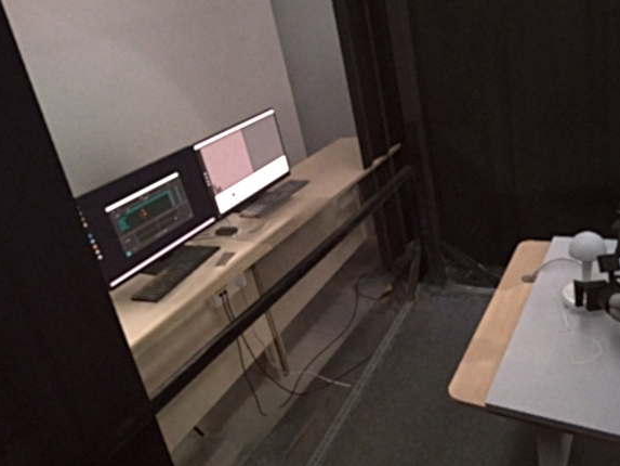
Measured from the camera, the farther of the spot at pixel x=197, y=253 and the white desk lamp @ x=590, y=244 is the spot at pixel x=197, y=253.
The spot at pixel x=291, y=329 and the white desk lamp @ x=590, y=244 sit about 1.70m from each other.
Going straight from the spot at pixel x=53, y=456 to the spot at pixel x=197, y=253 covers 0.98m.
